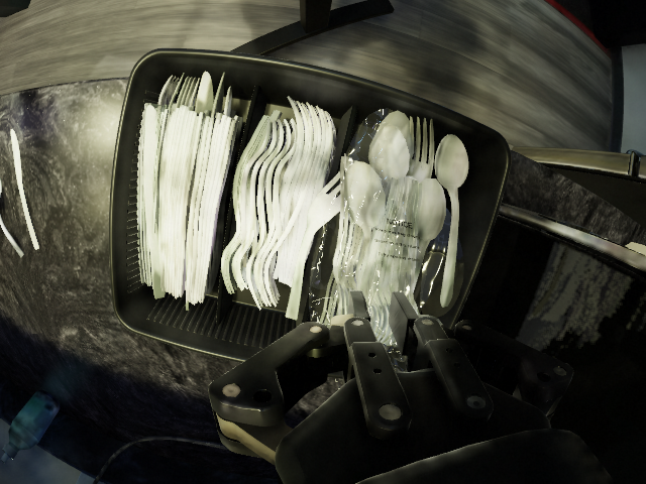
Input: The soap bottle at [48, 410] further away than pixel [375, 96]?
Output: yes
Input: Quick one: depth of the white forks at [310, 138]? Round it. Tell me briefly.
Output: Roughly 8 in.
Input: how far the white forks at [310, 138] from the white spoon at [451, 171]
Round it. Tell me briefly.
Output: They're about 5 in apart.
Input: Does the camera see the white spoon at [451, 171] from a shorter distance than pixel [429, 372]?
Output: no
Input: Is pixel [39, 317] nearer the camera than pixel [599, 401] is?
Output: no
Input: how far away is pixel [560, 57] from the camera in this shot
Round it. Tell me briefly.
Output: 35 in, roughly.
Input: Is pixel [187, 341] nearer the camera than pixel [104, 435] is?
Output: yes
